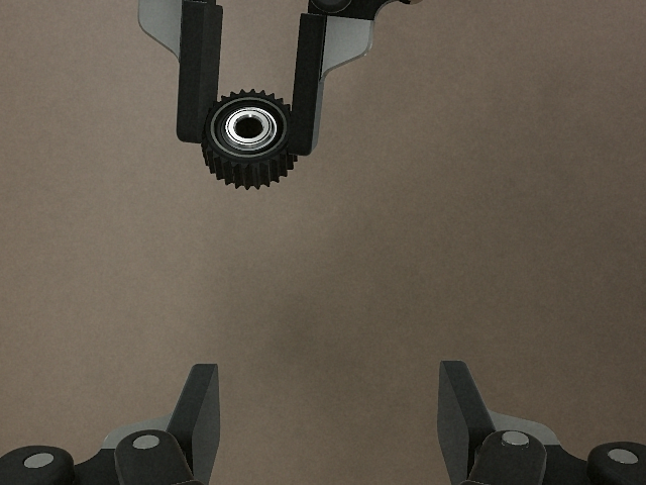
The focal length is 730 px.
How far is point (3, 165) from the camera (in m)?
0.306
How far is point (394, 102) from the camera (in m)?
0.325
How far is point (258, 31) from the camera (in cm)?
34.4
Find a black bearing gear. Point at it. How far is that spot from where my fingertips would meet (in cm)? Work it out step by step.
Where the fingertips would meet: at (328, 391), depth ≈ 19.0 cm
Black bearing gear: at (243, 129), depth ≈ 21.4 cm
Ahead = object depth − fingertip depth = 21.4 − 19.0 = 2.4 cm
Right of the fingertips ≈ -2.5 cm
Down from the fingertips ≈ -7.2 cm
Distance = √(ahead² + right² + down²) = √(2.4² + (-2.5)² + (-7.2)²) = 8.0 cm
